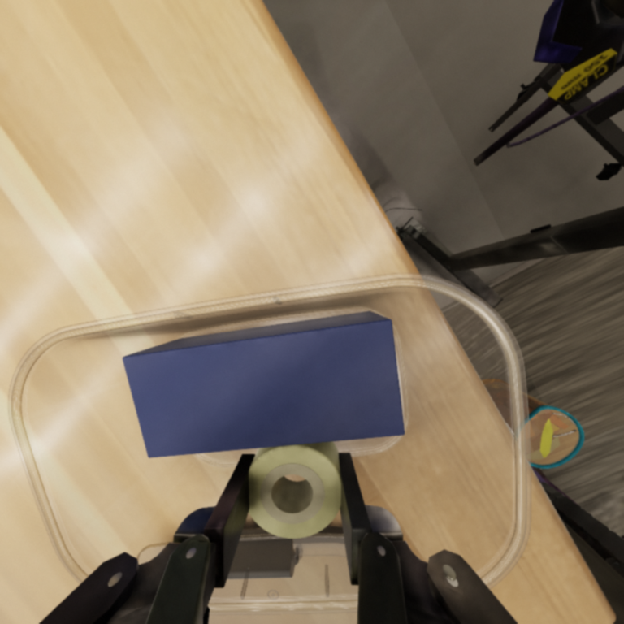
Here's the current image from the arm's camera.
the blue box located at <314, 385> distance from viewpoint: 83 mm
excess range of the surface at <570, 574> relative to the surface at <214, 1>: 27 mm
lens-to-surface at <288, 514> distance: 90 mm
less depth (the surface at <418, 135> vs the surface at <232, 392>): the surface at <232, 392>
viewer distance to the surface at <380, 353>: 80 mm
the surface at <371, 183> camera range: 987 mm
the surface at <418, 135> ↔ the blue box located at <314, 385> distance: 1397 mm
